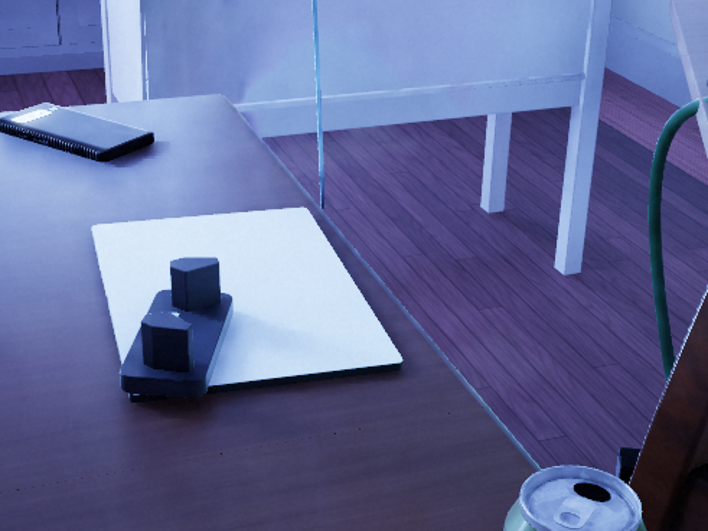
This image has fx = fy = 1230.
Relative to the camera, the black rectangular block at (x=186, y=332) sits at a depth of 833 millimeters.
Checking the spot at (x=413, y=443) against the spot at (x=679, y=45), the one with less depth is the spot at (x=413, y=443).
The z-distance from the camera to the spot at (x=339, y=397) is 865 millimeters.
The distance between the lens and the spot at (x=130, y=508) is 744 millimeters.
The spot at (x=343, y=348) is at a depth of 913 millimeters.
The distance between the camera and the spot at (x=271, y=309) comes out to 967 millimeters.
